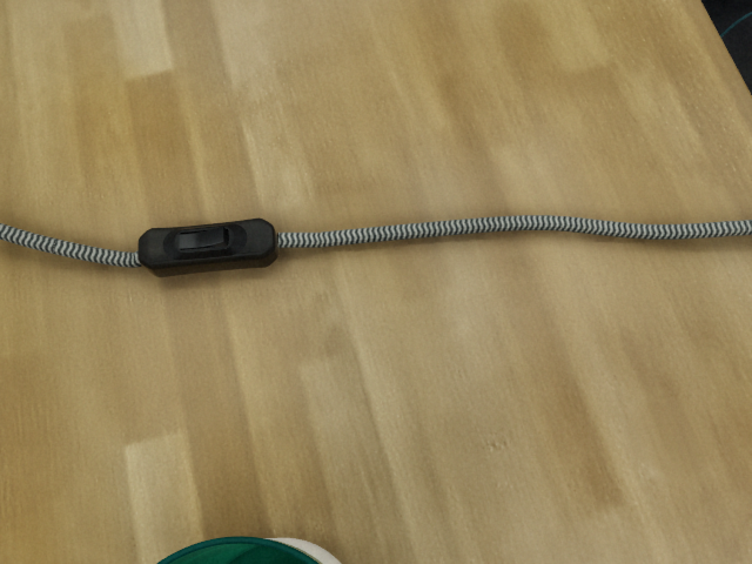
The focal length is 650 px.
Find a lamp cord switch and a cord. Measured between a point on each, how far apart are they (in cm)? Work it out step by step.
Lamp cord switch: at (225, 250), depth ≈ 28.6 cm
Cord: at (328, 239), depth ≈ 30.0 cm
Gap across the image ≈ 4.5 cm
Depth gap = 30.0 - 28.6 = 1.4 cm
Distance = √(gap across the image² + depth gap²) = √(4.5² + 1.4²) = 4.7 cm
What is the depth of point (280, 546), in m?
0.171
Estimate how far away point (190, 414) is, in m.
0.281
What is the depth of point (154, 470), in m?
0.273
